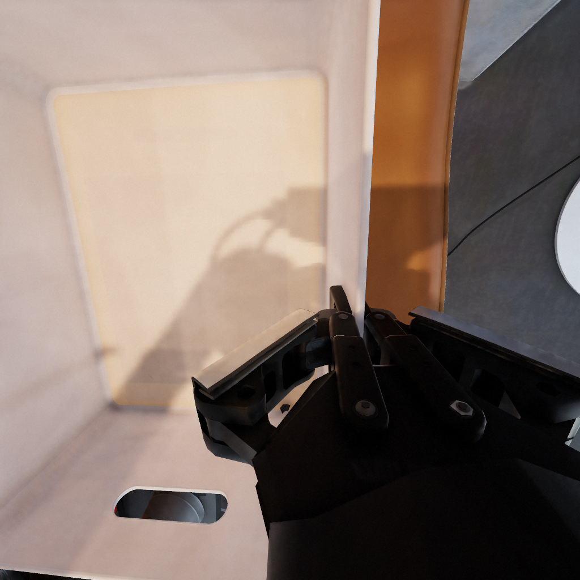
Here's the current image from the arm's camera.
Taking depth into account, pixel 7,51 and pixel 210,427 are 32 centimeters apart.
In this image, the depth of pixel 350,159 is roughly 13 centimeters.
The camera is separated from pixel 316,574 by 4 centimeters.
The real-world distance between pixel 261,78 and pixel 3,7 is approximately 17 centimeters.
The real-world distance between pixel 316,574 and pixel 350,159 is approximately 14 centimeters.
